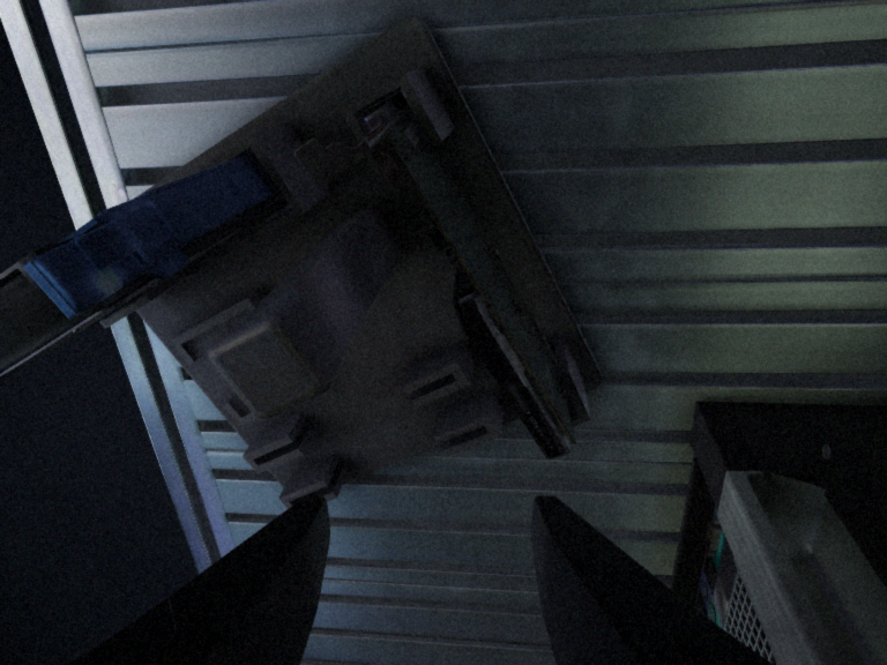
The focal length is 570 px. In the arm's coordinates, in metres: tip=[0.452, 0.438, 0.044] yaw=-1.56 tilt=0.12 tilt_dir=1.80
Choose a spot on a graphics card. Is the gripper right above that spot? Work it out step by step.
Graphics card: pixel (533, 391)
Where the gripper would land: (474, 282)
Gap right in the picture ~ 0.024 m
Gap up in the picture ~ -0.049 m
Picture right, in the arm's axes = (cos(yaw), sin(yaw)) = (cos(-1.56), sin(-1.56)) = (0.011, -1.000)
Picture up, in the arm's axes = (-sin(yaw), cos(yaw)) = (1.000, 0.011)
Move = gap right * picture right + gap up * picture up = 0.024 * (0.011, -1.000) + (-0.049) * (1.000, 0.011) = (-0.049, -0.025) m
New position = tip + move = (0.452, 0.438) + (-0.049, -0.025) = (0.403, 0.413) m
Length of the move = sqrt((-0.049)**2 + (-0.025)**2) = 0.055 m
Lined up (within 0.02 m)? 0.055 >= 0.02, so no
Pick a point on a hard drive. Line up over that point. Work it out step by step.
Hard drive: pixel (138, 243)
Where the gripper would land: (474, 282)
Gap right in the picture ~ -0.095 m
Gap up in the picture ~ 0.027 m
Picture right, in the arm's axes = (cos(yaw), sin(yaw)) = (cos(-1.56), sin(-1.56)) = (0.011, -1.000)
Picture up, in the arm's axes = (-sin(yaw), cos(yaw)) = (1.000, 0.011)
Move = gap right * picture right + gap up * picture up = -0.095 * (0.011, -1.000) + 0.027 * (1.000, 0.011) = (0.026, 0.095) m
New position = tip + move = (0.452, 0.438) + (0.026, 0.095) = (0.478, 0.533) m
Length of the move = sqrt(0.026**2 + 0.095**2) = 0.098 m
Already lined up (within 0.02 m)? 0.098 >= 0.02, so no
